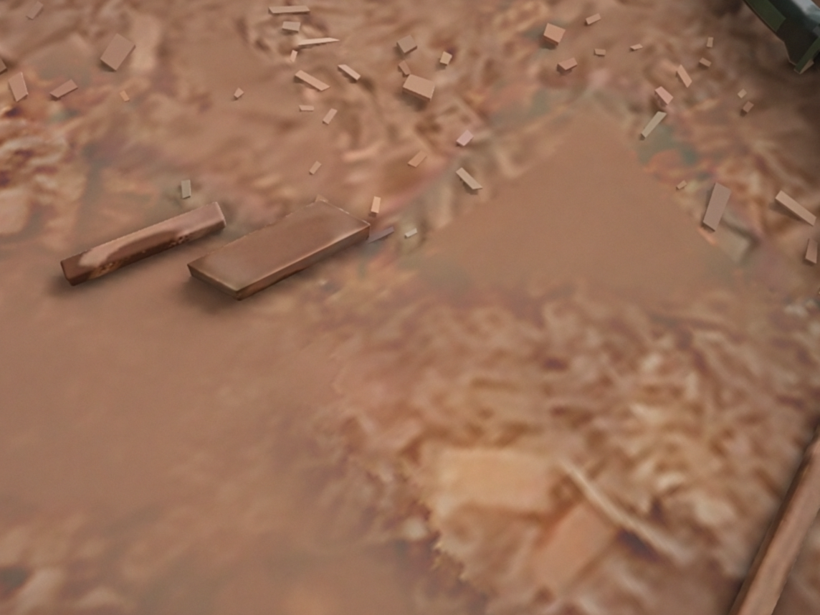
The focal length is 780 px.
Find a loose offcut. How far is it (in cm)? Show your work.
Pixel: (299, 244)
Opposite edges: (207, 285), (352, 215)
Size in pixels = sqrt((352 - 207)^2 + (285 - 215)^2) = 161 px
Real size ≈ 4.7 cm
Distance from the camera = focal length * real size / size in pixels = 780 * 4.7 / 161 = 22.8 cm
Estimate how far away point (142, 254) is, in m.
0.228
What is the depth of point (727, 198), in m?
0.246
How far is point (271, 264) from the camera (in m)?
0.224
